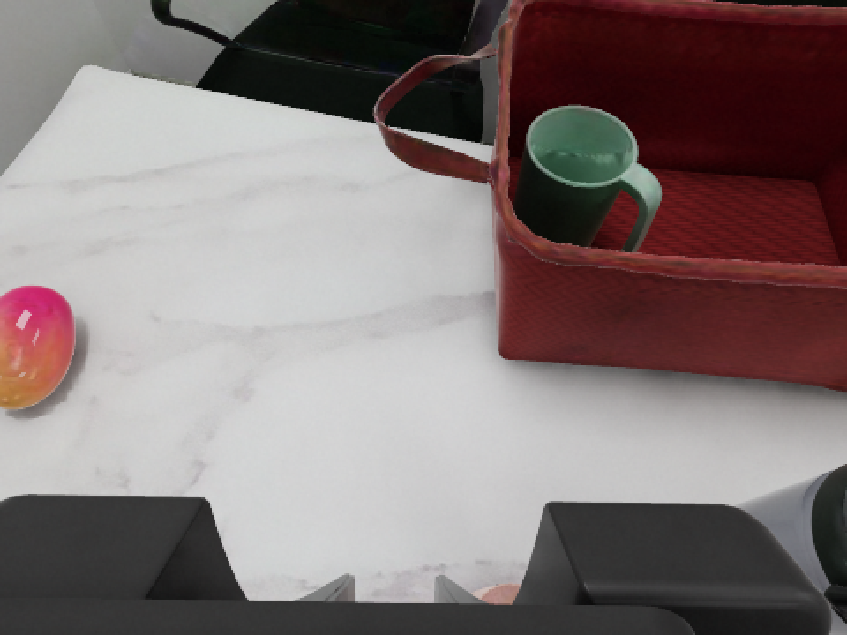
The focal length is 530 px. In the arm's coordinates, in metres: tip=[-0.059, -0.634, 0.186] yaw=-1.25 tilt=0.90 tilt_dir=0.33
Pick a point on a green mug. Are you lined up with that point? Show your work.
Green mug: at (562, 184)
Going straight down, the gripper lands at: (408, 595)
Error right in the image ≈ 0.112 m
Error up in the image ≈ 0.270 m
Image right, in the arm's axes = (cos(yaw), sin(yaw)) = (cos(-1.25), sin(-1.25)) = (0.315, -0.949)
Image up, in the arm's axes = (-sin(yaw), cos(yaw)) = (0.949, 0.315)
Move = error right × image right + error up × image up = 0.112 × (0.315, -0.949) + 0.270 × (0.949, 0.315) = (0.292, -0.021) m
Target = tip + move = (-0.059, -0.634) + (0.292, -0.021) = (0.233, -0.655) m
Distance to move = √(0.292² + (-0.021)²) = 0.293 m
Lined up (within 0.02 m)? 0.293 ≥ 0.02, so no
